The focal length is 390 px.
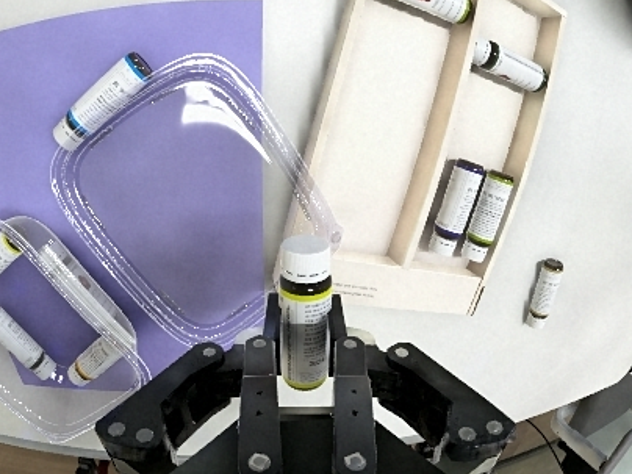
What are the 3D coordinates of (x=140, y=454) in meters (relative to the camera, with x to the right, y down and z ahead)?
(-0.051, 0.065, 0.094)

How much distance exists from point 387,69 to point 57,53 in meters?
0.24

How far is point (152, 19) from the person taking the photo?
0.700 ft

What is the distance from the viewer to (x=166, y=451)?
0.10m

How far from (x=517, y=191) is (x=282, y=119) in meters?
0.20

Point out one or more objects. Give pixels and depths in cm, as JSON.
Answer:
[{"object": "clear container", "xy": [204, 166], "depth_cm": 22.5}, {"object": "navy banded bottle", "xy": [457, 199], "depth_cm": 28.7}]

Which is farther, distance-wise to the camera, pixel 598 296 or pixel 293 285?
pixel 598 296

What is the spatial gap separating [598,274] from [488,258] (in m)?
0.23

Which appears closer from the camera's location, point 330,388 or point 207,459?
point 207,459

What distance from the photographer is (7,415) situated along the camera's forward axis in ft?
1.03

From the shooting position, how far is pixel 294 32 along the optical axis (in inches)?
9.41

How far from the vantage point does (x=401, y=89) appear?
268mm

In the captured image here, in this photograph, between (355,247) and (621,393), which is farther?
(621,393)

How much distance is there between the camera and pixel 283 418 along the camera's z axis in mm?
123

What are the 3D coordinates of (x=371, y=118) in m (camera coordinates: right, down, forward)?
(0.041, -0.086, 0.272)

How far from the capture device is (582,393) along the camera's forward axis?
51.7 cm

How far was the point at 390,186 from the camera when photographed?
11.65 inches

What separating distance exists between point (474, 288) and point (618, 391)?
1.48 metres
